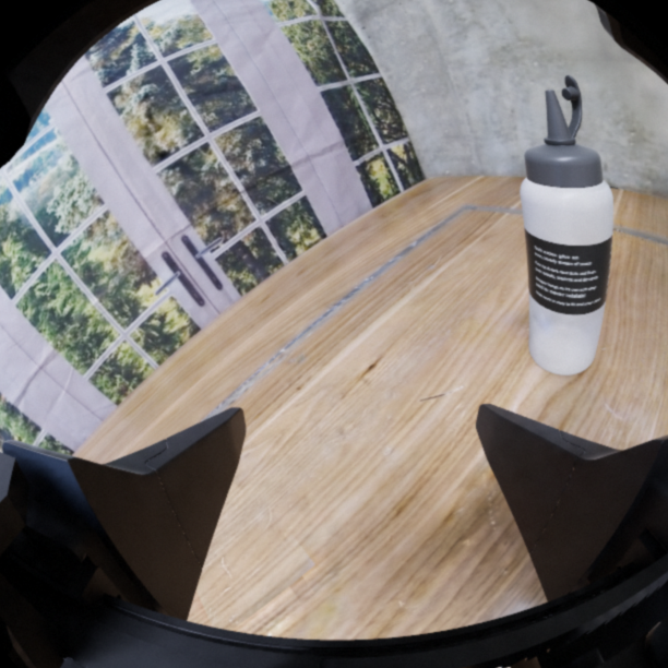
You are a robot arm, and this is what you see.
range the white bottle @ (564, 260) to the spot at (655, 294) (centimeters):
21
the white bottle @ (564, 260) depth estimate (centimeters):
14
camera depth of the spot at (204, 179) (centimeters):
49
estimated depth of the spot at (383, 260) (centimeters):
46
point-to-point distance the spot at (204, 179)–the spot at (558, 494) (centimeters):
62
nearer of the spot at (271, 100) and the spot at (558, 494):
spot at (558, 494)
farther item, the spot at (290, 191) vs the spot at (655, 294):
spot at (290, 191)
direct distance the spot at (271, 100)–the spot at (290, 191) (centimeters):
21
